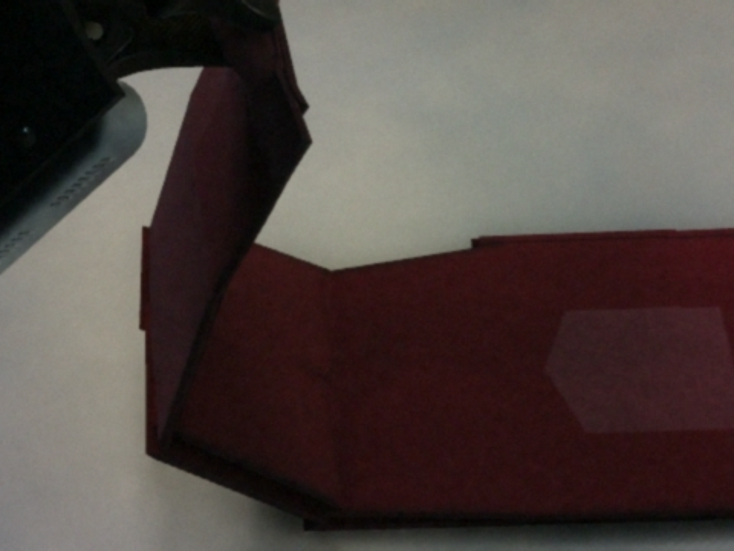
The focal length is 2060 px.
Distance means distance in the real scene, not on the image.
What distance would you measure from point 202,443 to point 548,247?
204 millimetres

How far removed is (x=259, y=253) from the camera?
0.894 m

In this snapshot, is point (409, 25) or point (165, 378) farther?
point (409, 25)

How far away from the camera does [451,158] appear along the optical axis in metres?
0.967

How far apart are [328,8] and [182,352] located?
318mm

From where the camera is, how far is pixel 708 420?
2.814ft

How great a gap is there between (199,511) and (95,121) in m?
0.285

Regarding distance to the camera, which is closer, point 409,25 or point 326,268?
point 326,268

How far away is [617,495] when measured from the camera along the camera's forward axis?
833mm

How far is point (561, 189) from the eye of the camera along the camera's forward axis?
956 mm

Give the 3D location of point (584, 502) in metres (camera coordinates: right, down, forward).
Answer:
(0.088, 0.091, 0.830)

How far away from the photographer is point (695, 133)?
98.0 centimetres

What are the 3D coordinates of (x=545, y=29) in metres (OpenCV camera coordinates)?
(0.089, -0.122, 1.026)

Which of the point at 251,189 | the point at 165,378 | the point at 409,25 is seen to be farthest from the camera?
the point at 409,25

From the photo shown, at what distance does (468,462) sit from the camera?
84.2 cm

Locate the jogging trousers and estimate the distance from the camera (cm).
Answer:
(601, 342), 88.4 cm

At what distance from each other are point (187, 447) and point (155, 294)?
70 mm

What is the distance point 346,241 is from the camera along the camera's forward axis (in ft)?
3.060
